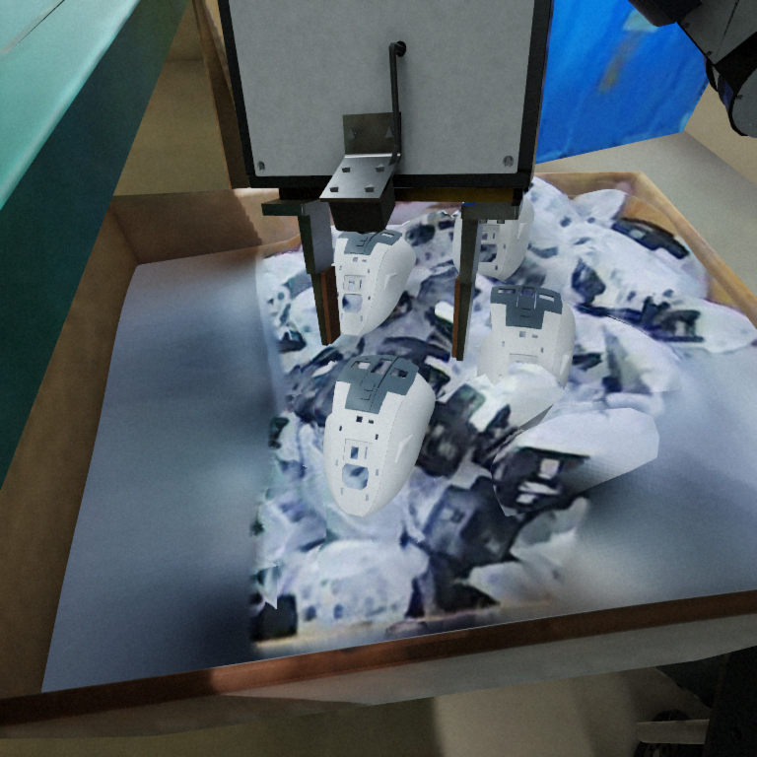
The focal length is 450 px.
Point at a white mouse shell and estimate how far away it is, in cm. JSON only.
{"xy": [401, 436], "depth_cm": 28.2}
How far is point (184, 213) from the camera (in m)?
0.44
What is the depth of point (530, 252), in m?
0.40
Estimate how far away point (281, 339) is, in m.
0.40
